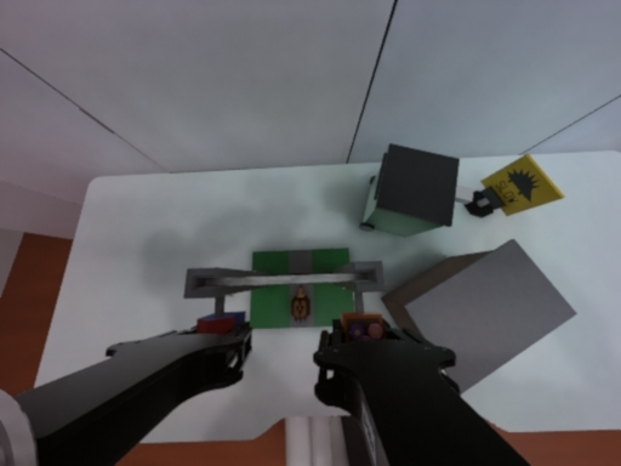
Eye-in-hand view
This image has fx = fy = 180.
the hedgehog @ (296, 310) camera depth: 30.6 centimetres
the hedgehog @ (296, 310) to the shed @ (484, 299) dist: 25.5 centimetres
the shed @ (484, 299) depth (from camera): 22.7 centimetres
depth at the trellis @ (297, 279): 16.8 centimetres
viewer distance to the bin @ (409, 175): 27.2 centimetres
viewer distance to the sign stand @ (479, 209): 37.5 centimetres
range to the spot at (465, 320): 22.2 centimetres
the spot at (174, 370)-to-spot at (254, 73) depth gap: 12.9 centimetres
